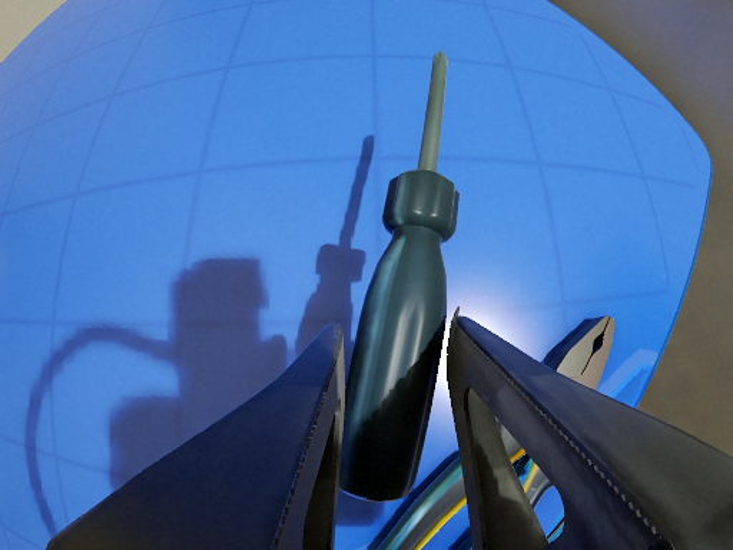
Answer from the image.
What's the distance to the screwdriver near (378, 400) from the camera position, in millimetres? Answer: 76 millimetres
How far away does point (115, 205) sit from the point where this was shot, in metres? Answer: 0.174 metres
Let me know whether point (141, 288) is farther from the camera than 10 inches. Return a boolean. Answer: False
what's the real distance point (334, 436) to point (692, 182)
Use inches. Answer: 13.8 inches
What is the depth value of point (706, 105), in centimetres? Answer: 21.7 centimetres
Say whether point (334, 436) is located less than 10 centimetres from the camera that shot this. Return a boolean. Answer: True
